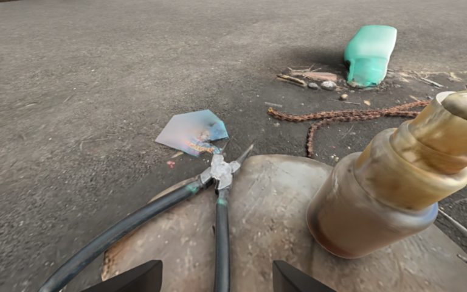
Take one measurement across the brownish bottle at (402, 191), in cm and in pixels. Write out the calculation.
Physical span ≈ 3.9 cm
Endpoints: (370, 142), (426, 228)
Span in pixels = √((426 − 370)² + (228 − 142)²) = 103 px
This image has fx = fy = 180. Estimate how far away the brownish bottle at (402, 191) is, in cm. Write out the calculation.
Distance from the camera = focal length × physical span ÷ span in pixels = 180 × 3.9 ÷ 103 = 6.8 cm
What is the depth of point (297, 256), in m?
0.109
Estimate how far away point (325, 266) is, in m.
0.105
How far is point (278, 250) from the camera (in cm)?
11.1
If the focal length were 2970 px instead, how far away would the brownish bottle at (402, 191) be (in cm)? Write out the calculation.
Distance from the camera = focal length × physical span ÷ span in pixels = 2970 × 3.9 ÷ 103 = 112.5 cm
